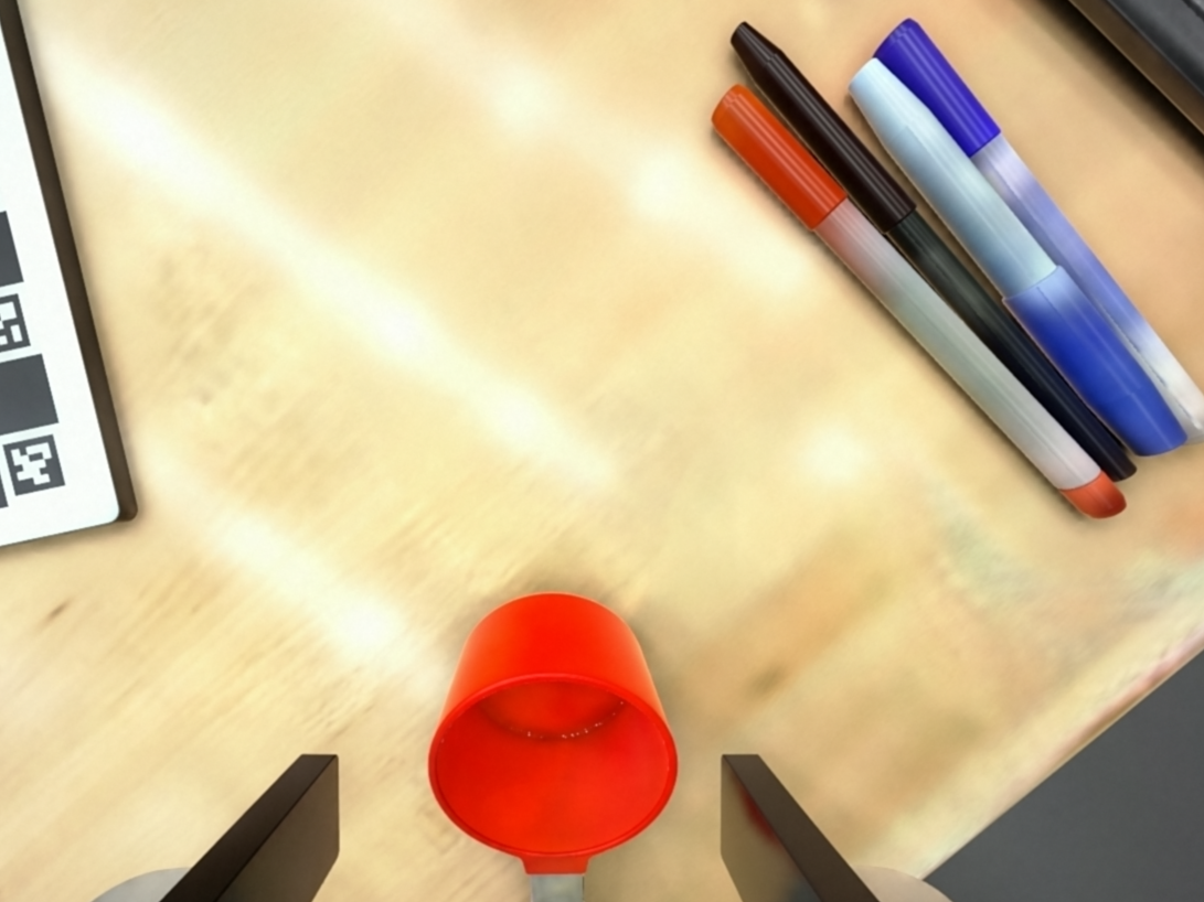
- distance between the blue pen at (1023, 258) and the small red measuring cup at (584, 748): 17.7cm
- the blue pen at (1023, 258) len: 7.4cm
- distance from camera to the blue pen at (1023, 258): 12.2cm
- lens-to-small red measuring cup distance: 13.1cm
